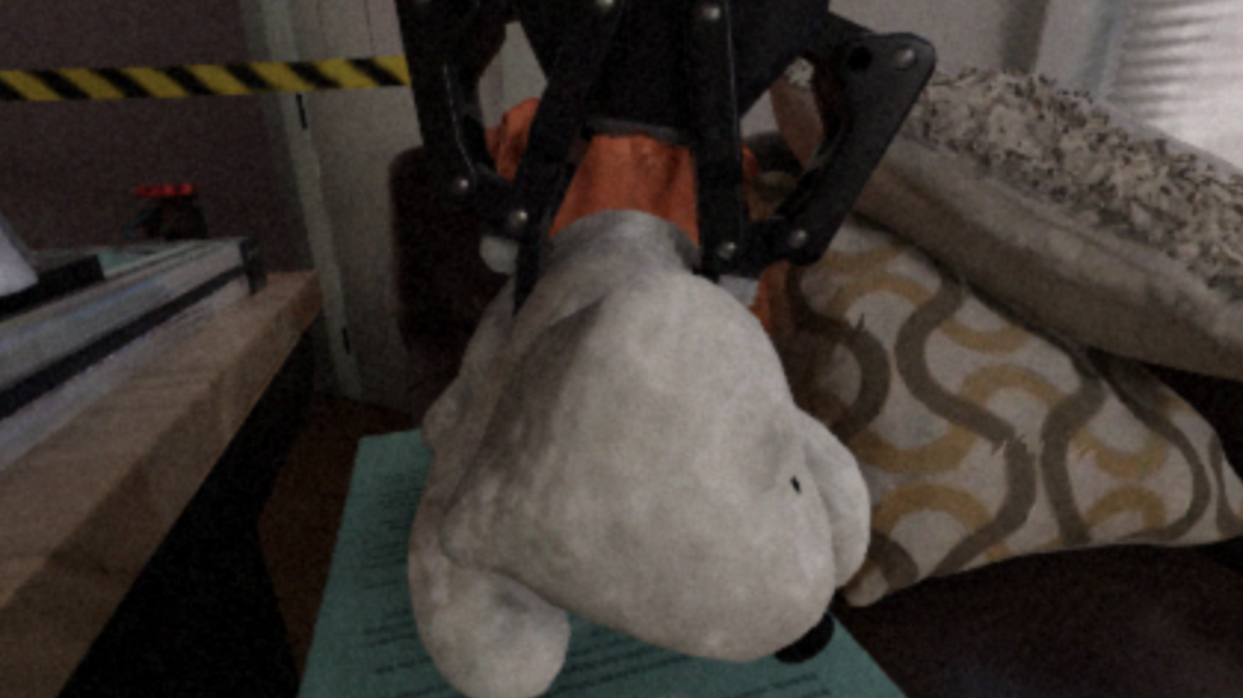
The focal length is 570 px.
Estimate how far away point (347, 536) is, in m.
0.225
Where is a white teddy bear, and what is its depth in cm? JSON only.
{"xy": [551, 468], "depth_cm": 9.9}
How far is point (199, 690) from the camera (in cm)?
22.8
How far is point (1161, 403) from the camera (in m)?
0.480
